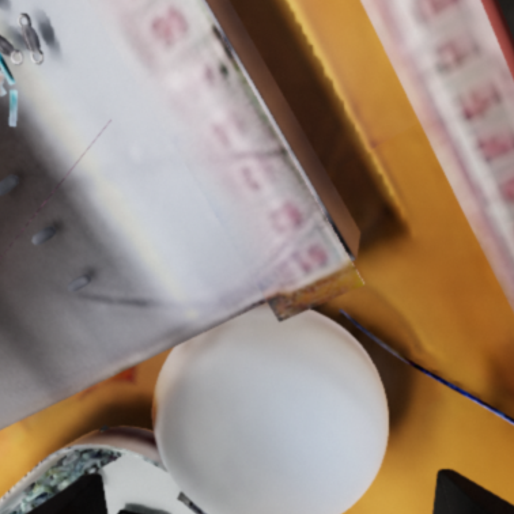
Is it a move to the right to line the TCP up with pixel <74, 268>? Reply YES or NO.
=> NO
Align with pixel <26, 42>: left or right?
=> Left!
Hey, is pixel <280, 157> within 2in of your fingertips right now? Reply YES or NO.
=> NO
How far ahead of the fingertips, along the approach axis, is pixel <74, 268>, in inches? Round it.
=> 1in ahead.
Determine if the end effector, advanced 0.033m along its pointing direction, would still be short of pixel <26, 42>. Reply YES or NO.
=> NO
